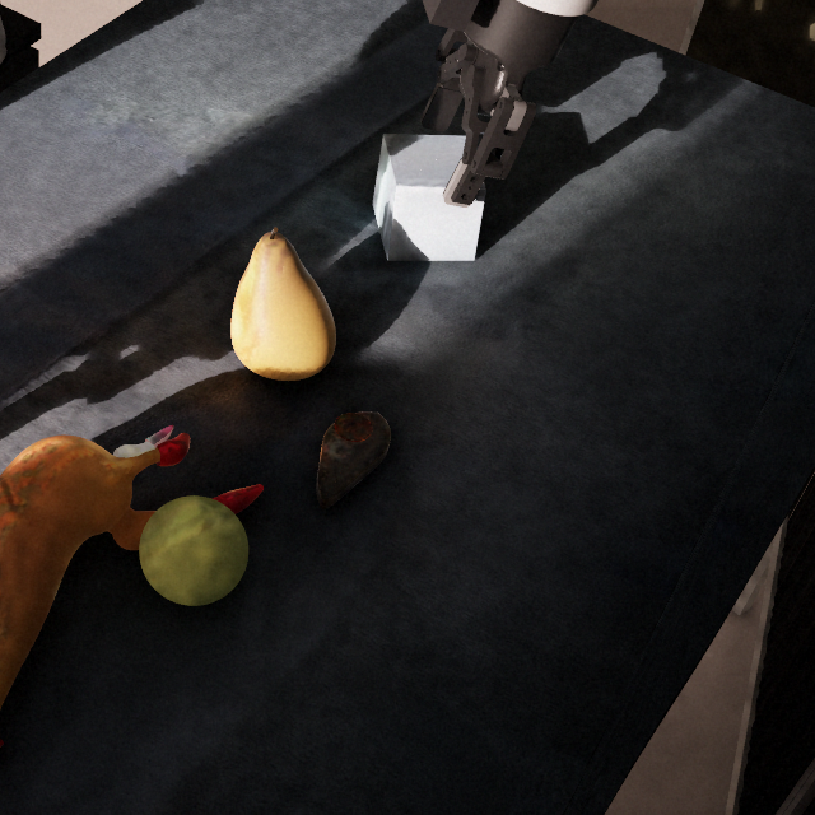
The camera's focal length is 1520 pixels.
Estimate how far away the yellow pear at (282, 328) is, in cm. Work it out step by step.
Real size ≈ 8.6 cm
Opposite edges: (245, 270), (312, 375)
Size in the image = √((312 - 245)² + (375 - 270)²) = 125 px
Distance = focal length · real size / size in the image = 1520 · 8.6 / 125 = 104.6 cm
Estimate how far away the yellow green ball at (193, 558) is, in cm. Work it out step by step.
Real size ≈ 6.5 cm
Opposite edges: (193, 495), (193, 605)
Size in the image = 605 - 495 = 110 px
Distance = focal length · real size / size in the image = 1520 · 6.5 / 110 = 89.8 cm
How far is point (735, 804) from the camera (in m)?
1.432
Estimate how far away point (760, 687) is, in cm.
152.2
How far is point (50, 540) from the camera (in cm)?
89.0
